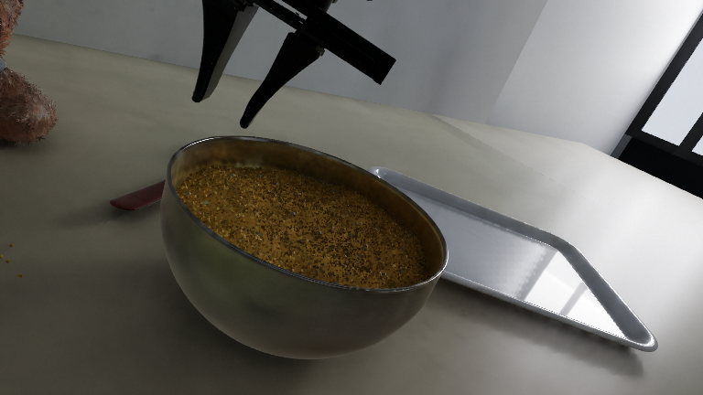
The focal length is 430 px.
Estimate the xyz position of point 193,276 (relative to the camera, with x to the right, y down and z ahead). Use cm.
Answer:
(-6.0, 3.0, 16.1)

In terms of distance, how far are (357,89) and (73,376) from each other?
78.1 centimetres

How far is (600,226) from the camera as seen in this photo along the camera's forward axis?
0.681 meters

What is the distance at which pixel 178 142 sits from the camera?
0.381 meters

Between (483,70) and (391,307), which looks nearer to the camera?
(391,307)

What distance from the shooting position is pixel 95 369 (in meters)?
0.167

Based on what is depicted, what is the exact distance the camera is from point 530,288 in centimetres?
37.0

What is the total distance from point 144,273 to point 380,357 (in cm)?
13.3

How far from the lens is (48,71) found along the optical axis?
0.417m

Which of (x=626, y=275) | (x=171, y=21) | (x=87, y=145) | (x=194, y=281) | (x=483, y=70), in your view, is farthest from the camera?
(x=483, y=70)

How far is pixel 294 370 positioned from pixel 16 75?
0.866 ft

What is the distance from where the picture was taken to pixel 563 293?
15.22 inches

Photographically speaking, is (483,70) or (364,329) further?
(483,70)

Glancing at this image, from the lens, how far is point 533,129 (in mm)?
1561

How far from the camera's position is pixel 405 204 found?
258mm

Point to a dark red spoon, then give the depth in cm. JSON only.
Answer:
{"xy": [130, 199], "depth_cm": 25.9}

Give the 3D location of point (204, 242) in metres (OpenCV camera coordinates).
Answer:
(-0.053, 0.016, 0.153)

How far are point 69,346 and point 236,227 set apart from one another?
0.264 feet
